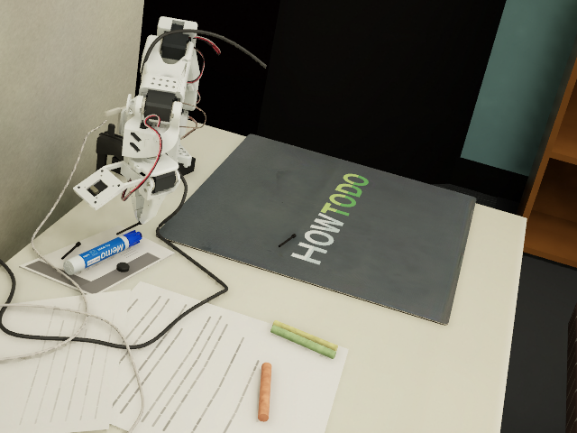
Between the blue marker near (102, 253) and the dark grey mat near (361, 225), the distance is 15.7 in.
distance from the orange stick near (263, 386) to the green stick near (284, 335) is roughly 4.2 in
The green stick near (284, 335) lies at roughly 41.0 in from the camera.
Measured in 3D, the distance from the yellow stick near (311, 338) to point (334, 192) is 16.1 in.
From the viewpoint of this photo, the dark grey mat near (361, 225) is 52.2 in away.
